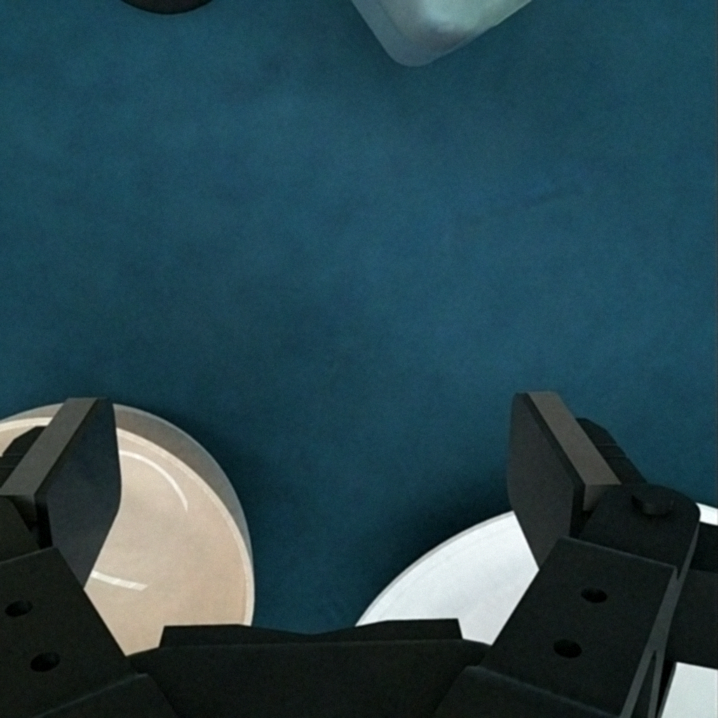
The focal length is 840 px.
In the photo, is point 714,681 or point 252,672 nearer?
point 252,672

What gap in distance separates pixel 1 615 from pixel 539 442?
0.273ft

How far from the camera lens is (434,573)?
0.305 m

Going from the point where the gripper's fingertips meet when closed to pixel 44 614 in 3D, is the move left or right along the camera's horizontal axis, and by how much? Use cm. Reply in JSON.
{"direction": "left", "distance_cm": 2.2}

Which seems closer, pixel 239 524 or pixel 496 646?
pixel 496 646

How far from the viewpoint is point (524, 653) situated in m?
0.074

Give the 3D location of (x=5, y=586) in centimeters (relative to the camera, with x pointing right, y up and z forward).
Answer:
(-3.5, -2.2, 8.3)

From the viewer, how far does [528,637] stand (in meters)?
0.076

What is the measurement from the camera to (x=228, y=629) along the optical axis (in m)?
0.088

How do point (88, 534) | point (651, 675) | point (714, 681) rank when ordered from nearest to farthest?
point (651, 675) < point (88, 534) < point (714, 681)

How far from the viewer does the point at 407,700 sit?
77mm

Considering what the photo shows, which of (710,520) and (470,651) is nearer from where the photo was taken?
(470,651)

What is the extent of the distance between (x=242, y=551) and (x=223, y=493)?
0.062ft

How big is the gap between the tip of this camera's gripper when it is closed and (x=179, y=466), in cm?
11.5

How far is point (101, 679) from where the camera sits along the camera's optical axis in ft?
0.232

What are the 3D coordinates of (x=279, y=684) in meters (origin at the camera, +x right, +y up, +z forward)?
(-0.007, -0.030, 0.079)

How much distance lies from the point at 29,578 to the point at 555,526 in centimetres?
7.4

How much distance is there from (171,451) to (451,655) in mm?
187

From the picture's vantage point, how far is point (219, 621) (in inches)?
11.93

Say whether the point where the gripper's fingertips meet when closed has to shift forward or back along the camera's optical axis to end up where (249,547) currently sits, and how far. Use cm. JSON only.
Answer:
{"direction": "forward", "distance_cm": 11.9}

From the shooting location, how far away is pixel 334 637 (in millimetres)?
87

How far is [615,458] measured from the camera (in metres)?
0.132

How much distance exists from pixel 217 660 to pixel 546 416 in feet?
0.241

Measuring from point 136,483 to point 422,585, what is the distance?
11.5cm

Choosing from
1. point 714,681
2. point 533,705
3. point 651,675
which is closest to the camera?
point 533,705

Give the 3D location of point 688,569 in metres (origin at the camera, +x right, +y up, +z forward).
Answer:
(0.041, -0.026, 0.104)

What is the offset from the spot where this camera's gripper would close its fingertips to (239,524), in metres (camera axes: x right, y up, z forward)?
(-0.030, -0.037, 0.114)
